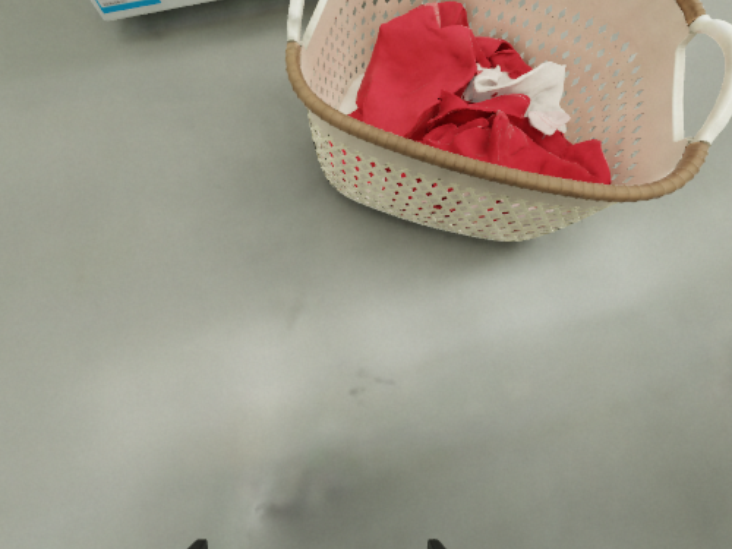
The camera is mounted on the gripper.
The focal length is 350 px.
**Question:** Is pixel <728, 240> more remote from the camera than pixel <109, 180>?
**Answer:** yes

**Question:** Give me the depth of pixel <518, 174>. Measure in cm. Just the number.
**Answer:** 22.9

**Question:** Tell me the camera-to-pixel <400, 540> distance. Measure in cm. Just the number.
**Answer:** 30.6

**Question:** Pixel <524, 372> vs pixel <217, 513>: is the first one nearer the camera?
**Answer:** no

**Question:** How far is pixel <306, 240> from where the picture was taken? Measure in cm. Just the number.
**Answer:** 36.3

